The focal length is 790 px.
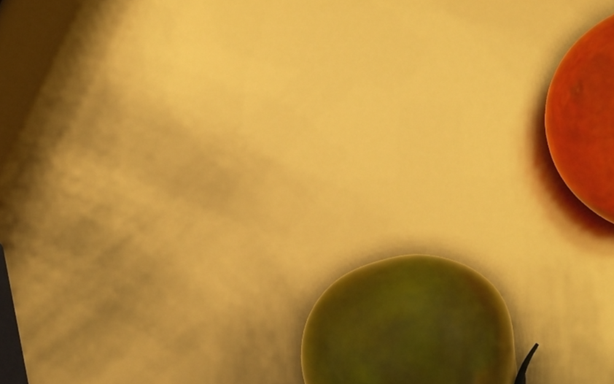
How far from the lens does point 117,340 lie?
0.547ft

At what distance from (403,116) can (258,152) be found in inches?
1.25

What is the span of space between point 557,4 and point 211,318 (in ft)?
0.32

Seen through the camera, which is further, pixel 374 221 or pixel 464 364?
pixel 374 221

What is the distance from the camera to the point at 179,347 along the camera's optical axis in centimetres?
16.5

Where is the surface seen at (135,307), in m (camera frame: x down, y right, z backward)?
(0.025, -0.036, -0.167)

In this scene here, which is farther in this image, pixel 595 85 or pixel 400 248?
pixel 400 248

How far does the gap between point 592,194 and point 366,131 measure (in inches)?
1.89

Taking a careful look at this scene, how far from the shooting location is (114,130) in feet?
0.57

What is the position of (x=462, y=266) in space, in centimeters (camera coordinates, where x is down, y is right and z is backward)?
(1.3, 2.7, -13.5)

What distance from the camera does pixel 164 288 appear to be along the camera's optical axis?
16.7 cm

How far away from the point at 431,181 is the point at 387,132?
0.01 meters

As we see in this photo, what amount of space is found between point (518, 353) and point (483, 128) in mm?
46

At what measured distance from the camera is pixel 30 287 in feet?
0.56

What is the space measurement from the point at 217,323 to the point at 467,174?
60 millimetres

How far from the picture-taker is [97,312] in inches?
6.62

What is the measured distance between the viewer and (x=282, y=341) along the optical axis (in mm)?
162

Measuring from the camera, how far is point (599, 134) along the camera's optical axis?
13.5 cm

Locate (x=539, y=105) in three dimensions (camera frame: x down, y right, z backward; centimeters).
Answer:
(-1.8, 4.8, -16.2)

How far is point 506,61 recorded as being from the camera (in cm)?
16.5

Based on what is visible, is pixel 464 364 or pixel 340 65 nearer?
pixel 464 364
